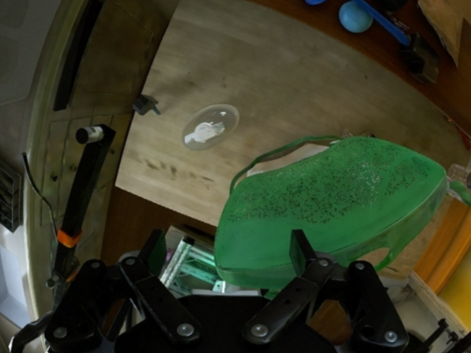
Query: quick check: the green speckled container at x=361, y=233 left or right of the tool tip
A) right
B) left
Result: A) right
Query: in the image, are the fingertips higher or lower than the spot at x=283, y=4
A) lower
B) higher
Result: A) lower
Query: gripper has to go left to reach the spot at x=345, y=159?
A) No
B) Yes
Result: A) No
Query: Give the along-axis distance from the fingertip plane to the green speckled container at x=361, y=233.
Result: 0.8 cm.
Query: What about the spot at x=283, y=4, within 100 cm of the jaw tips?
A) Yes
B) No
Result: A) Yes
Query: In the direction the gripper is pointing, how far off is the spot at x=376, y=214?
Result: 1.9 cm.
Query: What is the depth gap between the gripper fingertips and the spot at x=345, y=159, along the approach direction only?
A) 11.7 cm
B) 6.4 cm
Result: A) 11.7 cm
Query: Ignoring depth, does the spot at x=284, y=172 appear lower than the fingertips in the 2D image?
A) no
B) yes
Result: A) no
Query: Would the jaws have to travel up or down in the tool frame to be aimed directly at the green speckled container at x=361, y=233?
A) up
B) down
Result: B) down
